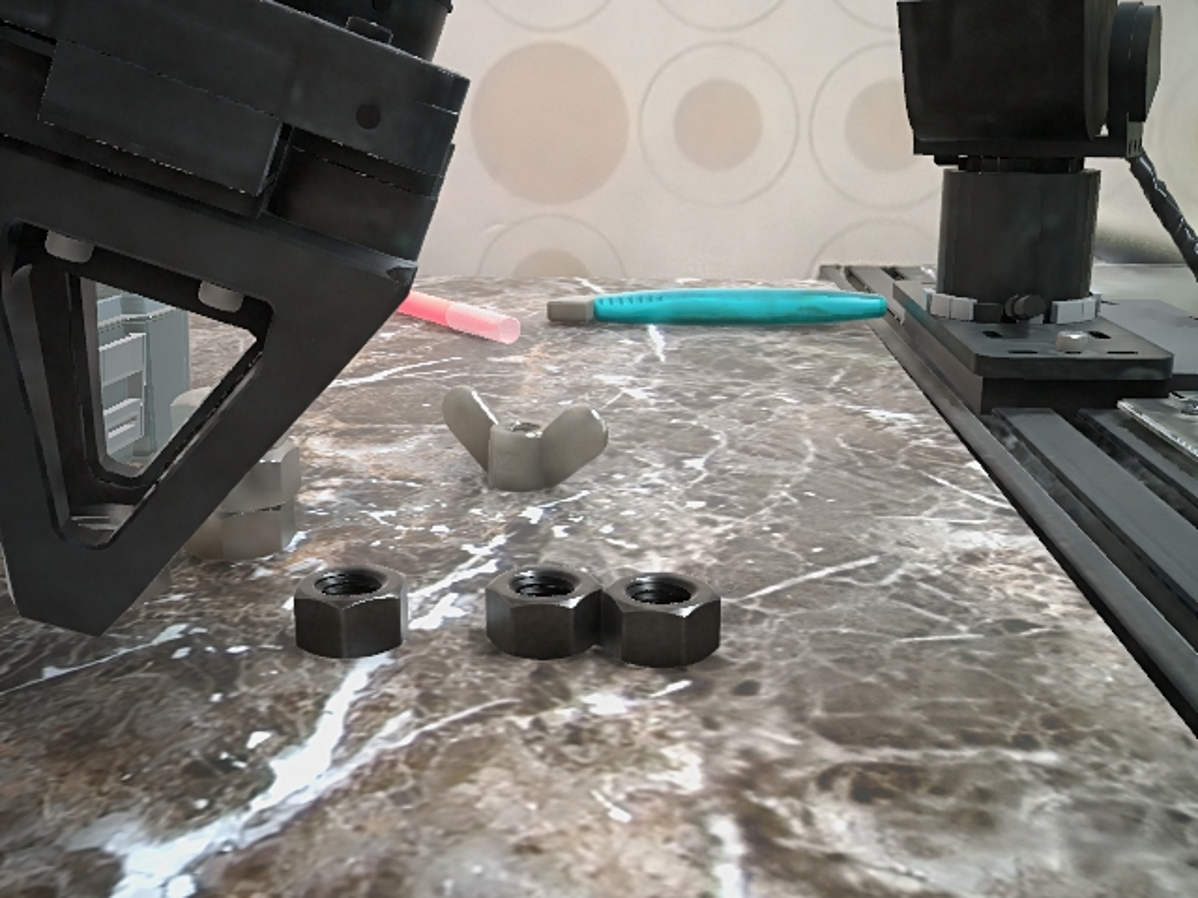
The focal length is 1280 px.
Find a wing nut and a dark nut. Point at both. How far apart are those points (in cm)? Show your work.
Wing nut: at (508, 461), depth ≈ 34.9 cm
Dark nut: at (347, 616), depth ≈ 24.2 cm
Offset in the image plane ≈ 3.6 cm
Depth offset = 34.9 − 24.2 = 10.7 cm
Straight-line distance = √(offset in the image plane² + depth offset²) = √(3.6² + 10.7²) = 11.3 cm
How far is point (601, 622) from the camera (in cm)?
25.2
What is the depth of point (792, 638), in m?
0.26
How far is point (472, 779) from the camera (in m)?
0.20
